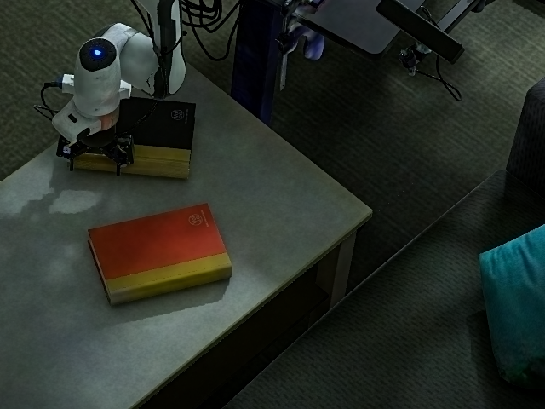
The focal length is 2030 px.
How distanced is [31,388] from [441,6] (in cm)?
173.8

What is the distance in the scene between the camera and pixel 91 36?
485.8 cm

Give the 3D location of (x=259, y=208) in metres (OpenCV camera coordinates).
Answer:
(-0.026, 0.008, 4.029)

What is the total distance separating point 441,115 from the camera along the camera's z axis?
4.794 m

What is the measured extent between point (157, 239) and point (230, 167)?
10.26 inches

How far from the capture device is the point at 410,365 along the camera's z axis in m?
3.862

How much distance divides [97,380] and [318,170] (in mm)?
664

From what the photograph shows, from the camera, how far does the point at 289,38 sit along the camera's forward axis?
157.17 inches

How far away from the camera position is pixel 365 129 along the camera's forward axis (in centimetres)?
475.0

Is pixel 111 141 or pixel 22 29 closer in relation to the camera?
pixel 111 141

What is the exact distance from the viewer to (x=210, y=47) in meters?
4.866

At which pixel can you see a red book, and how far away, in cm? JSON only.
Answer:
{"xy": [117, 250], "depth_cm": 388.9}

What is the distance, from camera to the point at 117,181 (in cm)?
404.1

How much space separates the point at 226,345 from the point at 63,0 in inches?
46.41

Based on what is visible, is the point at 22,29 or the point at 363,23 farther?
the point at 22,29

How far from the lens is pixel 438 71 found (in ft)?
12.577

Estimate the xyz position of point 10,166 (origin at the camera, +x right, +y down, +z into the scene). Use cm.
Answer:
(-59.2, -8.6, 460.4)
